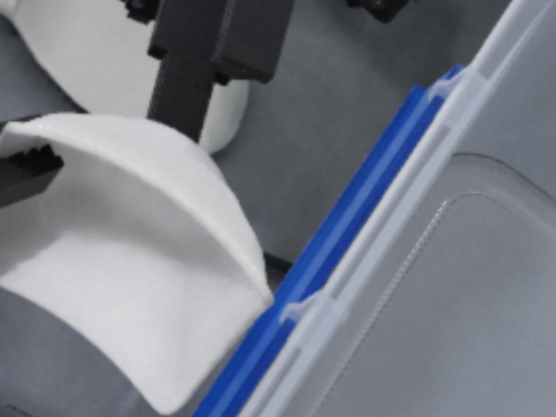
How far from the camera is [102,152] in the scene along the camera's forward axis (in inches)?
33.35

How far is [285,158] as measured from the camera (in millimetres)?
1186

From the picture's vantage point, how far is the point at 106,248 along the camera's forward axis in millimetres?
914

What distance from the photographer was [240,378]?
3.333 ft

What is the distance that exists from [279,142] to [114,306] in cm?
28.1

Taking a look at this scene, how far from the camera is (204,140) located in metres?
1.168

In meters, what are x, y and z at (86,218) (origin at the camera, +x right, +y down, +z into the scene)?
(-0.053, 0.003, 0.913)

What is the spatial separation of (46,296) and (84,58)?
257 millimetres

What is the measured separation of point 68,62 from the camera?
3.791ft

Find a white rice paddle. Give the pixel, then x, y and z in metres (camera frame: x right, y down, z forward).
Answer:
[124, 78], at (-0.054, -0.045, 1.162)

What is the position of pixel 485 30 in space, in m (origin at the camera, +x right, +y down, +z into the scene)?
(0.078, -0.067, 1.244)

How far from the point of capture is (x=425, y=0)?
1.239 metres

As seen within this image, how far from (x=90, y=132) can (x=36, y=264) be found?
2.80 inches

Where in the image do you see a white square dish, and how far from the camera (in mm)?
[170, 302], 913 mm

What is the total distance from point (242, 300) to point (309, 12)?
35.6 cm

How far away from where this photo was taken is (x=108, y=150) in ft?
2.782
